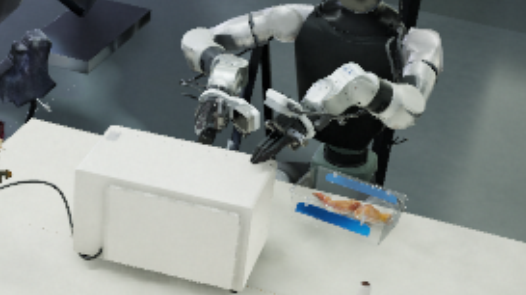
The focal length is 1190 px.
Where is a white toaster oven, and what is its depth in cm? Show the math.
Position in the image: (118, 209)
Opposite edges: (75, 182), (267, 229)
Span in the image = sqrt((267 - 75)^2 + (229 - 182)^2) = 198 px
Actual span: about 34.6 cm
Distance = focal length * actual span / span in the image = 1190 * 34.6 / 198 = 207.9 cm
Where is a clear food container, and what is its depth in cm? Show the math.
Position in the image: (307, 209)
Opposite edges: (292, 187), (396, 223)
Span in the image = sqrt((396 - 292)^2 + (223 - 187)^2) = 110 px
Actual span: about 21.1 cm
Distance = focal length * actual span / span in the image = 1190 * 21.1 / 110 = 228.3 cm
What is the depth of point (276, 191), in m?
2.364
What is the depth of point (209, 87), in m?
2.235
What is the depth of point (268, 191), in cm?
206.9
